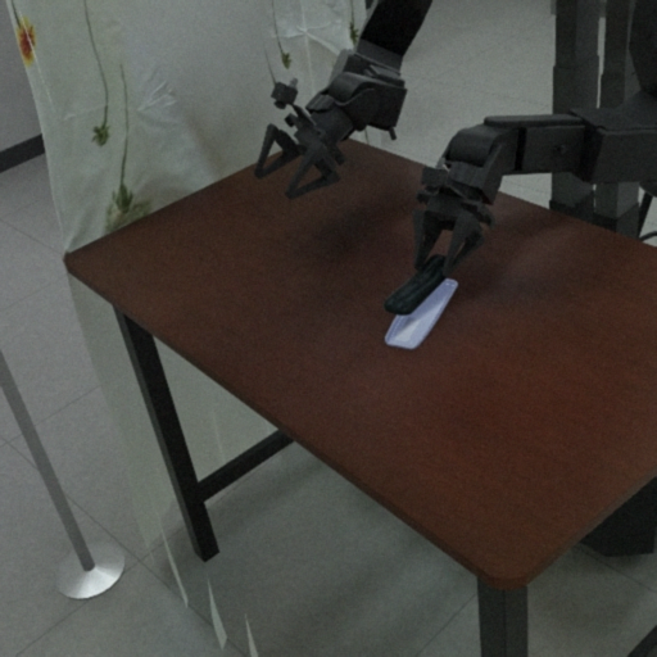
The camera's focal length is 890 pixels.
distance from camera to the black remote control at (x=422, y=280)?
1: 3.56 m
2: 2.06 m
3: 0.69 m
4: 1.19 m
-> 4
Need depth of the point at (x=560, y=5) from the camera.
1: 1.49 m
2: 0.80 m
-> 1
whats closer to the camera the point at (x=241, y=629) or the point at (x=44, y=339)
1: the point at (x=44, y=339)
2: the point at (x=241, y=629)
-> 2
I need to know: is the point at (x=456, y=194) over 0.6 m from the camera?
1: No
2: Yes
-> 2
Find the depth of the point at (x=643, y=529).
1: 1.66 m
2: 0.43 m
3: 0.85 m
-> 1
